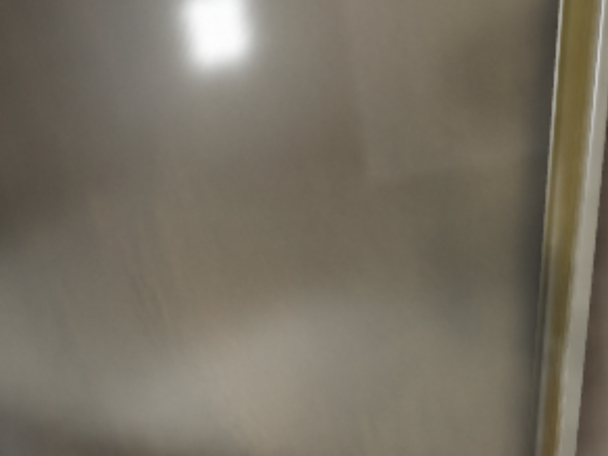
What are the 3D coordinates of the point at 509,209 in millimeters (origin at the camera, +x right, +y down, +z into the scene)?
(42, -4, 199)

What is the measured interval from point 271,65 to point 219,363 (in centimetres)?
9.1

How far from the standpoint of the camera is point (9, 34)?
278 mm

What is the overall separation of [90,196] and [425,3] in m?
0.129

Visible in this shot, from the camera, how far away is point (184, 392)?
29.0cm

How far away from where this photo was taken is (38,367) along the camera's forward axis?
33.3cm

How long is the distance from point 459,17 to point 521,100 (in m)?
0.021

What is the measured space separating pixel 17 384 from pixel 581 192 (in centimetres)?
24.1

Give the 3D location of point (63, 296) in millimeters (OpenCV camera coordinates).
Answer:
(-73, 20, 309)

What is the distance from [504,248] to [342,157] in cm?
4.3

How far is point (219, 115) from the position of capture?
0.240m

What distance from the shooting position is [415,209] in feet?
0.703

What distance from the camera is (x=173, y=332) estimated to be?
28.3 cm

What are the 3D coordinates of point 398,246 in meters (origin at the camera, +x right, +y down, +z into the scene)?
(0.022, 0.004, 0.221)

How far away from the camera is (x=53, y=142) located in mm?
284

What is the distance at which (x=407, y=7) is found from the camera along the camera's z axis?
0.196 m

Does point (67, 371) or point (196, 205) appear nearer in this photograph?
point (196, 205)

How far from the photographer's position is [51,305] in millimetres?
315

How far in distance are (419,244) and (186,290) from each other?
0.265 ft
